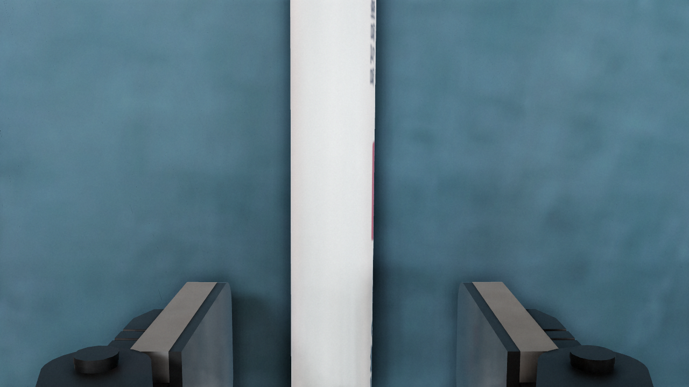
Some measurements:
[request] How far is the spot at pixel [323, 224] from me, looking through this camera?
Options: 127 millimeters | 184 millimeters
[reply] 127 millimeters
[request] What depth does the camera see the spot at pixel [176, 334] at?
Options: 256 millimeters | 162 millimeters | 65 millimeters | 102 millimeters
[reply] 102 millimeters
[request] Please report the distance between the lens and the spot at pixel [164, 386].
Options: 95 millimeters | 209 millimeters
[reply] 95 millimeters
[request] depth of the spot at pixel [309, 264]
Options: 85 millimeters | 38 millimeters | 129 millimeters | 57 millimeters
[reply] 129 millimeters
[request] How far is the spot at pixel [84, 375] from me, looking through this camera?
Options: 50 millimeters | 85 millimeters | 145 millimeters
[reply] 85 millimeters
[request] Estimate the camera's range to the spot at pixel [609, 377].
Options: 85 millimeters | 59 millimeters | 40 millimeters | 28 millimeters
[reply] 85 millimeters
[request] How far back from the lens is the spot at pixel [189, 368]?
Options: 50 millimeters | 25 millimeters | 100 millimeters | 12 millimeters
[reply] 100 millimeters
